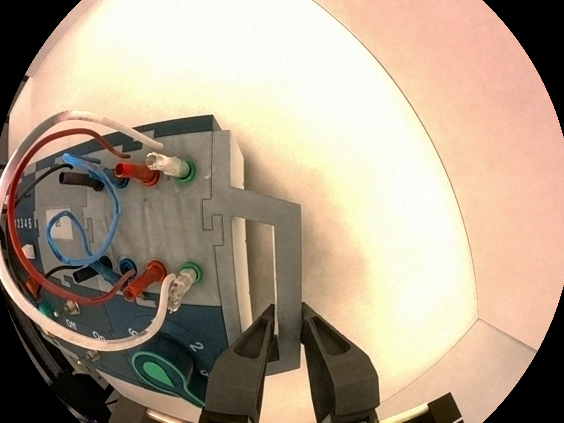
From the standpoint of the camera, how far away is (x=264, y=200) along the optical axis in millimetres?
104

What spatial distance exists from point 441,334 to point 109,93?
2.075 feet

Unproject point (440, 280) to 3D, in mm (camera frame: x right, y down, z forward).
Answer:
(226, 98, 212)

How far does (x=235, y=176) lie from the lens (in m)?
0.12

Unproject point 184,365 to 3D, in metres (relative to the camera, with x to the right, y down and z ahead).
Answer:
(-0.063, 0.101, 0.093)

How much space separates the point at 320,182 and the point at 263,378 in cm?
16.9

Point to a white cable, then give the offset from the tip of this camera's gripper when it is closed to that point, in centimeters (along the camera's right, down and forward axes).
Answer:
(125, 343), offset (-4.5, -3.6, -8.9)

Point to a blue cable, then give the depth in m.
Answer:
[71,159], 0.048 m

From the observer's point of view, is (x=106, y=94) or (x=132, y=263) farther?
(x=106, y=94)

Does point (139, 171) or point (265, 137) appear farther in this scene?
point (265, 137)

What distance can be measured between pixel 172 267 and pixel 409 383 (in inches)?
17.60

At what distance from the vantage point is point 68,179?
0.06 meters

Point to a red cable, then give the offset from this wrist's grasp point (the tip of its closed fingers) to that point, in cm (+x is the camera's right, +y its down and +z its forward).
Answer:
(94, 134), offset (-7.9, -10.3, -7.2)

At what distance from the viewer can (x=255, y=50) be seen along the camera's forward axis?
0.18 meters

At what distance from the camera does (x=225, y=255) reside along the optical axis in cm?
10.4

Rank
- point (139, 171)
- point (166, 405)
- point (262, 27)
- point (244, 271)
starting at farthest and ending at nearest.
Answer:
point (166, 405), point (262, 27), point (244, 271), point (139, 171)

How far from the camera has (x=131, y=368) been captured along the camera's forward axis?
0.10 metres

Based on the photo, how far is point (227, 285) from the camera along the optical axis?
105 mm

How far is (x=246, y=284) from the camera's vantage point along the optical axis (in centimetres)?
16.3

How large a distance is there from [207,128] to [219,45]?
17.1cm
